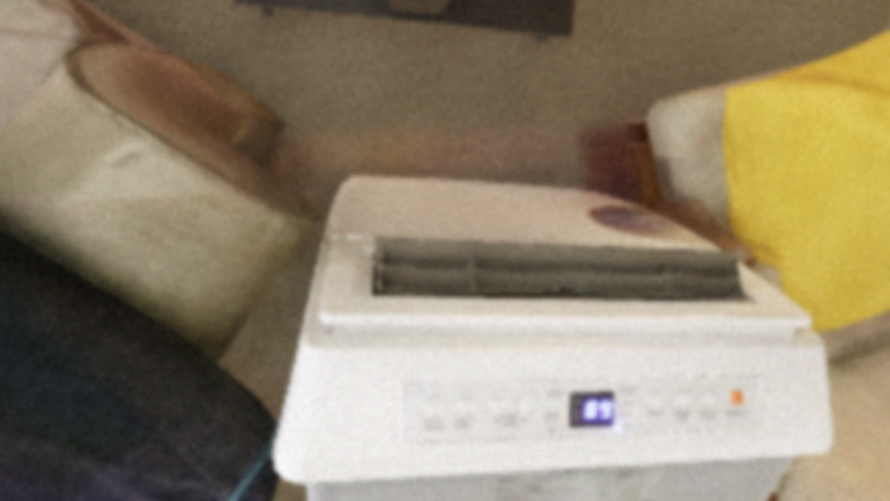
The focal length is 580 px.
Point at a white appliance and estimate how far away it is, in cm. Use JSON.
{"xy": [661, 379], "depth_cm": 49.2}
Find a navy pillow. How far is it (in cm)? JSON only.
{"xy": [1, 381], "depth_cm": 37.1}
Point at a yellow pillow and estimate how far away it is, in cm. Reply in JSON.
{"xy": [844, 214], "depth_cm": 78.2}
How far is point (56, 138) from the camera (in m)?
0.482
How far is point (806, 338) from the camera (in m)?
0.538
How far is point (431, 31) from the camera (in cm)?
115.1
